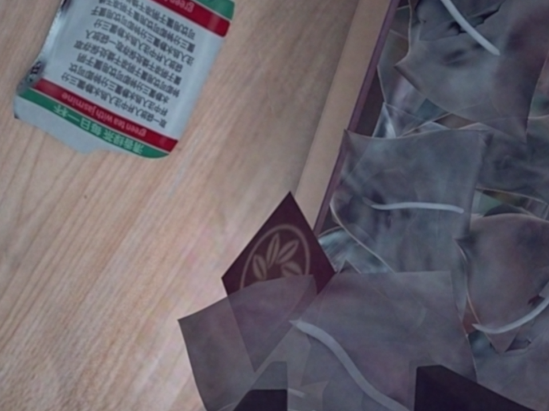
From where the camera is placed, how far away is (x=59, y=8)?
0.178 metres

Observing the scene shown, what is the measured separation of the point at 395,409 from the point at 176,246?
0.144m

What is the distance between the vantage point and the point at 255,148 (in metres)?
0.198

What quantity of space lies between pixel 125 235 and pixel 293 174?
7.3 centimetres

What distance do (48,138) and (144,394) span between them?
120mm

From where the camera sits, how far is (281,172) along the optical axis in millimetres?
201

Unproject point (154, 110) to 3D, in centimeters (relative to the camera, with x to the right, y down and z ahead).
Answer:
(-4.4, -3.5, 19.1)

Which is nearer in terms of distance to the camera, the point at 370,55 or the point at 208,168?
the point at 370,55

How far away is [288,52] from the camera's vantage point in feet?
0.616

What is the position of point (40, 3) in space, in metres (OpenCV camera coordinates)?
(-0.082, -0.071, 0.183)

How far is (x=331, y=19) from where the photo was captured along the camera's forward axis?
0.604 ft

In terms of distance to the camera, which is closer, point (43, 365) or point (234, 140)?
point (234, 140)

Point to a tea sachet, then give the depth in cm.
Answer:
(116, 102), 18.9 cm

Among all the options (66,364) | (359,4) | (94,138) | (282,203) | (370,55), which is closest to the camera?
(282,203)

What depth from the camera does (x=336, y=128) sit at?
0.148m

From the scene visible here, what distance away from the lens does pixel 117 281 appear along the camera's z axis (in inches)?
8.51

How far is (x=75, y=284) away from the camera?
217mm

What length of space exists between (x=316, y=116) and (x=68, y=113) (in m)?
0.091
